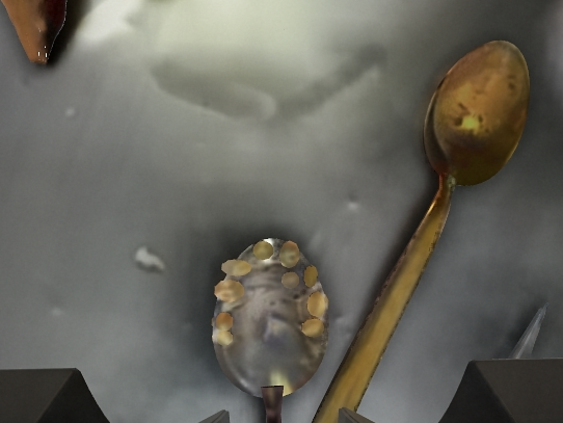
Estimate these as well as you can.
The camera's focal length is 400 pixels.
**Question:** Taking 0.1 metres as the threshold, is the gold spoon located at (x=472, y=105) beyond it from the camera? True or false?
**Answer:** true

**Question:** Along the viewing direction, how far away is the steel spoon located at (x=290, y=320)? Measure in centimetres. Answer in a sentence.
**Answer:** The steel spoon located at (x=290, y=320) is at a depth of 16.7 centimetres.

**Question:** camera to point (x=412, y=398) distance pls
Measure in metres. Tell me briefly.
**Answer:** The camera is separated from point (x=412, y=398) by 0.177 metres.

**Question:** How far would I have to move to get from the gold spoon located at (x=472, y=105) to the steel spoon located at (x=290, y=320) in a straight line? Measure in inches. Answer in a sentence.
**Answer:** Between the gold spoon located at (x=472, y=105) and the steel spoon located at (x=290, y=320), the distance is 5.0 inches.

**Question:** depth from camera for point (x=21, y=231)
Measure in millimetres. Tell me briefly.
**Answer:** The range from the camera to point (x=21, y=231) is 155 millimetres.

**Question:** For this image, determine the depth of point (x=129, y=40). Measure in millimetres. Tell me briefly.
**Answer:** The depth of point (x=129, y=40) is 161 millimetres.

